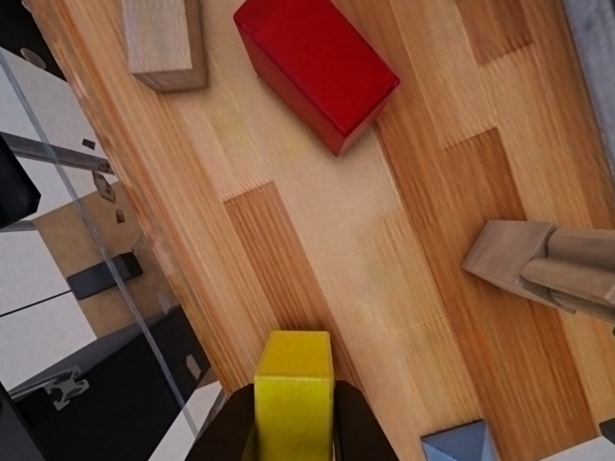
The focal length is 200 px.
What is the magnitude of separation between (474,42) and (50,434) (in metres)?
0.498

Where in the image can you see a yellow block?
(283, 416)

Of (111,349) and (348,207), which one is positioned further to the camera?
(111,349)

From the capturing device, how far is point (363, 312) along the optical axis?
115mm

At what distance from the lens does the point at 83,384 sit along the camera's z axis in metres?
0.158

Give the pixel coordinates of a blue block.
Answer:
[458,456]

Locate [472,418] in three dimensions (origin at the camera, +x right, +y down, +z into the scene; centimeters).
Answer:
(9.9, 11.4, 11.9)

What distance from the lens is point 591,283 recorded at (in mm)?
59

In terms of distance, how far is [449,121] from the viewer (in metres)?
0.106

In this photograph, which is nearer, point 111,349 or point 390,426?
point 390,426

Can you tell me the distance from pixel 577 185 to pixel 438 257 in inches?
3.24

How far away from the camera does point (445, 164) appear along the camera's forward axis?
10.8cm

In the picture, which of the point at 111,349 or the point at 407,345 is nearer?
the point at 407,345

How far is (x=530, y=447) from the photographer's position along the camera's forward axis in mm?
120

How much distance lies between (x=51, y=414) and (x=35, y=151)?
34.1 cm

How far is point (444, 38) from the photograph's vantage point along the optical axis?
103 mm

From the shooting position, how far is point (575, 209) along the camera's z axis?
0.107 meters

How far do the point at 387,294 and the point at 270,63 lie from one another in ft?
0.402

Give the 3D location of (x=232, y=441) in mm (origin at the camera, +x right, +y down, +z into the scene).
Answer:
(-23, 66, 63)

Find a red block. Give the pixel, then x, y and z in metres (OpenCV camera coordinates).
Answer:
(305, 25), at (-0.001, -0.074, 0.075)
